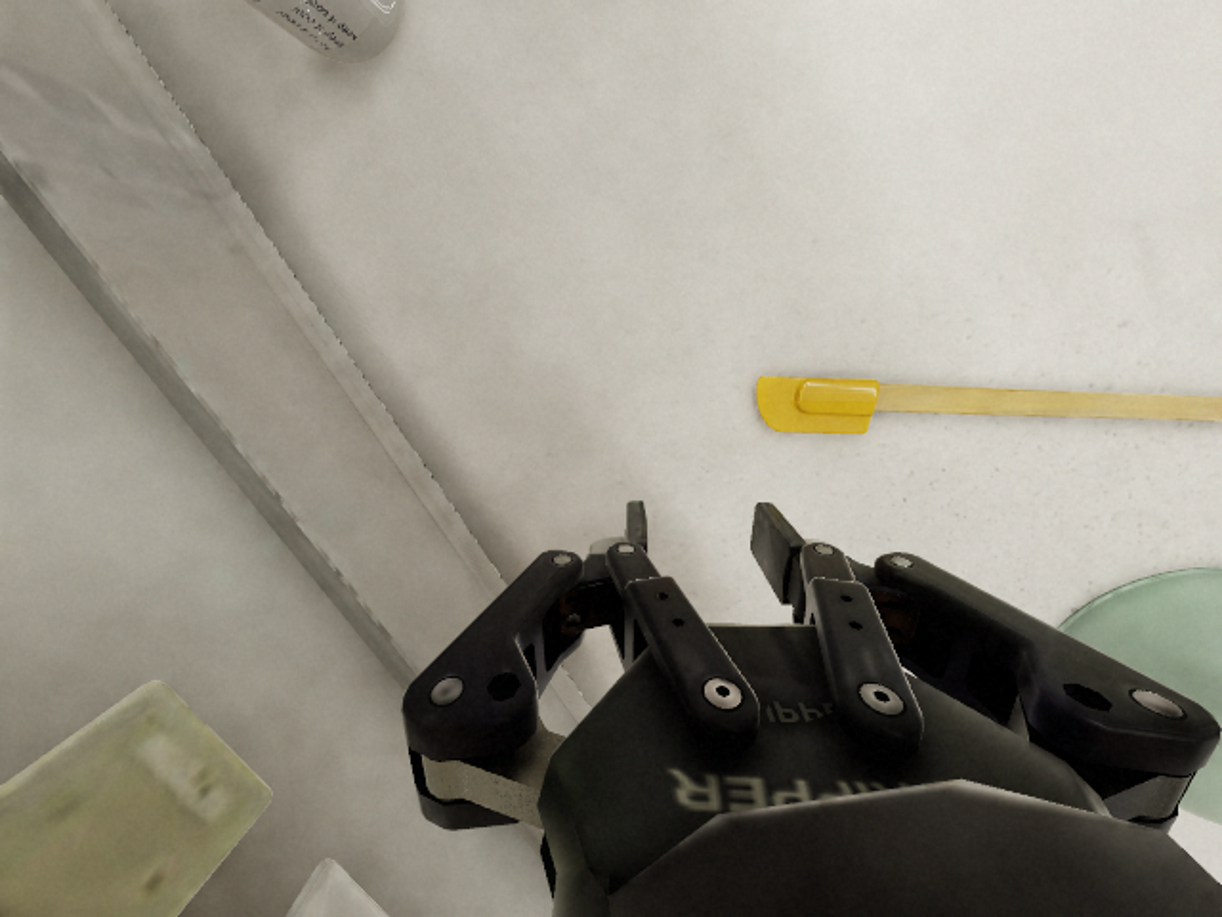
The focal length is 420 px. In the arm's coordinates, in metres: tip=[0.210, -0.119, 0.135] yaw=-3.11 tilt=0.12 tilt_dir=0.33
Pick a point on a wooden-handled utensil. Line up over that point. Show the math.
Wooden-handled utensil: at (831, 409)
Going straight down, the gripper lands at: (688, 435)
Gap right in the image ≈ 0.086 m
Gap up in the image ≈ 0.021 m
Image right, in the arm's axes = (cos(yaw), sin(yaw)) = (cos(-3.11), sin(-3.11)) = (-1.000, -0.032)
Image up, in the arm's axes = (-sin(yaw), cos(yaw)) = (0.032, -1.000)
Move = gap right × image right + gap up × image up = 0.086 × (-1.000, -0.032) + 0.021 × (0.032, -1.000) = (-0.085, -0.024) m
Target = tip + move = (0.210, -0.119) + (-0.085, -0.024) = (0.125, -0.143) m
Length of the move = √((-0.085)² + (-0.024)²) = 0.088 m
Lined up before moving (within 0.02 m)? 0.088 ≥ 0.02, so no
